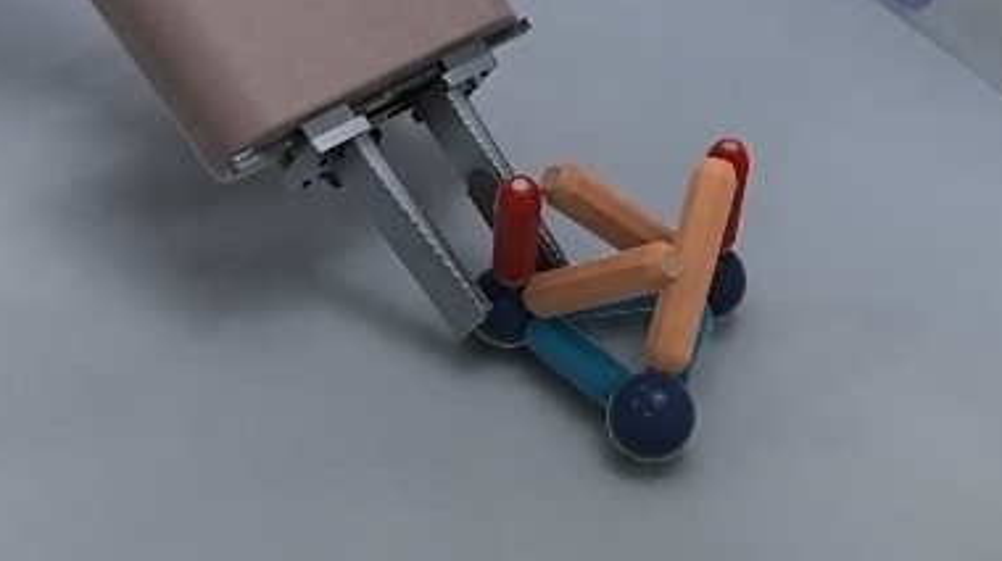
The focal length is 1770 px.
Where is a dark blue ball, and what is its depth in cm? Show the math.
Position in the image: (636, 412)
Endpoints: (607, 416), (696, 416)
Size in pixels = 696 − 607 = 89 px
Physical size ≈ 3.3 cm
Distance from the camera = focal length × physical size ÷ size in pixels = 1770 × 3.3 ÷ 89 = 65.6 cm
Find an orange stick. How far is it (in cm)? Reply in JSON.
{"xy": [644, 264], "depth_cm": 64.1}
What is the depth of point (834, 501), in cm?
67.2
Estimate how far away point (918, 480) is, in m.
0.686
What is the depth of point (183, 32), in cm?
66.4
